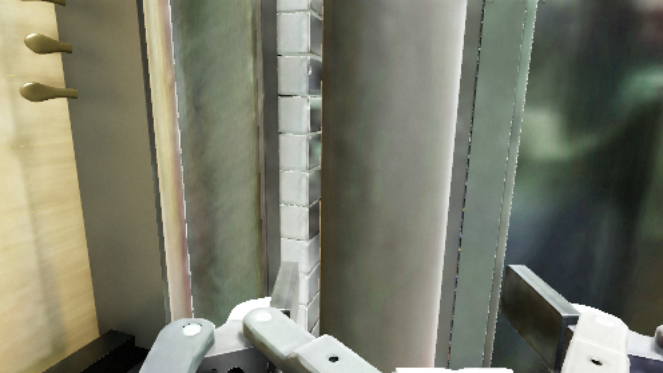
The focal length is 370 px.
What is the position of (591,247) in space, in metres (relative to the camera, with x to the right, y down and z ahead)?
(0.326, 0.077, 0.461)

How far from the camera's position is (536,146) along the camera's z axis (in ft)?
1.503

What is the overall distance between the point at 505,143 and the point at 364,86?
348 millimetres

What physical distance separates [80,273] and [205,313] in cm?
83.3

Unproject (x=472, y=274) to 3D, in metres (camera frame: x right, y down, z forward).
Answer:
(0.194, 0.121, 0.506)

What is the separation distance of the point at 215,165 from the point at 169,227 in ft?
0.181

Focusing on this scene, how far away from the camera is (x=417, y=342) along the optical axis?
223mm

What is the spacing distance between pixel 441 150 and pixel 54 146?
0.904 meters

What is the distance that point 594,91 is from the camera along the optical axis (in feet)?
1.401

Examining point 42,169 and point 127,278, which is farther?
point 127,278

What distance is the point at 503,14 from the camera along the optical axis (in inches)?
16.98

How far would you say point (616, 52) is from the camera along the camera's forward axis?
1.355 ft

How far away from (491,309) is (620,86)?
1.042ft

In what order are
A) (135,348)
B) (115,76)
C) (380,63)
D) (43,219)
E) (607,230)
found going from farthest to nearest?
(135,348), (43,219), (115,76), (607,230), (380,63)

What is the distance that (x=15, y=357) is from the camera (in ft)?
2.533

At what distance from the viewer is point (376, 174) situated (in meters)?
0.185

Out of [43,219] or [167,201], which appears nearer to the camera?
[167,201]

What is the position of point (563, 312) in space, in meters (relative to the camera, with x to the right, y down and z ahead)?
(0.073, 0.040, 0.116)

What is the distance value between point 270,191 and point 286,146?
3.1cm

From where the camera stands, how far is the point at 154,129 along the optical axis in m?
0.235

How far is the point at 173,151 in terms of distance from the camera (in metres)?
0.229

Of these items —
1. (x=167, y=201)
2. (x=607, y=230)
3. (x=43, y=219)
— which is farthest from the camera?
(x=43, y=219)

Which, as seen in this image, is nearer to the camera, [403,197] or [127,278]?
[403,197]
